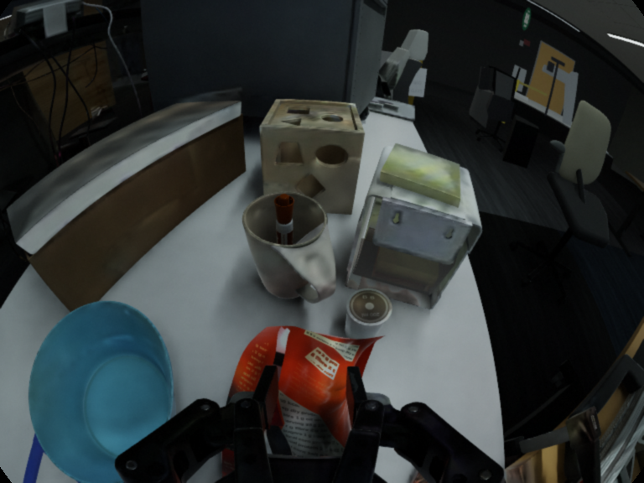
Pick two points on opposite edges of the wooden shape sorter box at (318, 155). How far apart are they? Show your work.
True span ≈ 13.9 cm
Opposite edges: (260, 150), (360, 160)
Span in the image = sqrt((360 - 260)^2 + (160 - 150)^2) = 100 px
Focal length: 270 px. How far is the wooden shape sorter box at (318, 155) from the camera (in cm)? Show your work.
Depth = focal length * true span / span in the image = 270 * 13.9 / 100 = 37.5 cm
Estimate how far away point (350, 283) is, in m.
0.333
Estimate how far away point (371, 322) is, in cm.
24.5
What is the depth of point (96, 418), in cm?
16.9
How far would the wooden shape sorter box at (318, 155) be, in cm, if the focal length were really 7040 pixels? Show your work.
Depth = focal length * true span / span in the image = 7040 * 13.9 / 100 = 978.6 cm
